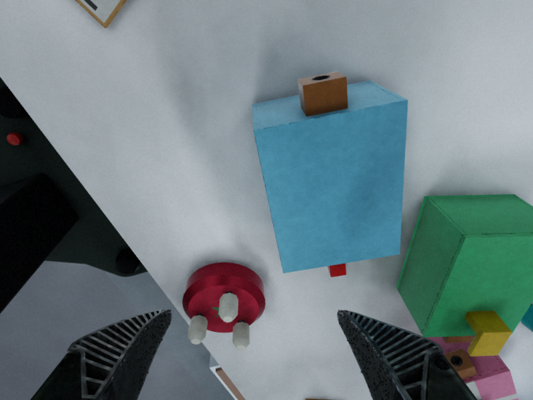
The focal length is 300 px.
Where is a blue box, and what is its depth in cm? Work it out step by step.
Pixel: (346, 151)
Endpoints: (265, 188), (404, 159)
Size in the image = sqrt((404 - 265)**2 + (188 - 159)**2) = 142 px
True size ~ 7.9 cm
Distance = focal length * true size / size in the image = 300 * 7.9 / 142 = 16.7 cm
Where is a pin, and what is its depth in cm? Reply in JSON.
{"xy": [228, 308], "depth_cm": 23.4}
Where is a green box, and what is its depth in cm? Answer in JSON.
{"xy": [496, 269], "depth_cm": 21.2}
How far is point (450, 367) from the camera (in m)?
0.117
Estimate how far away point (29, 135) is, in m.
0.686
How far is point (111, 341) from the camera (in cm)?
13.1
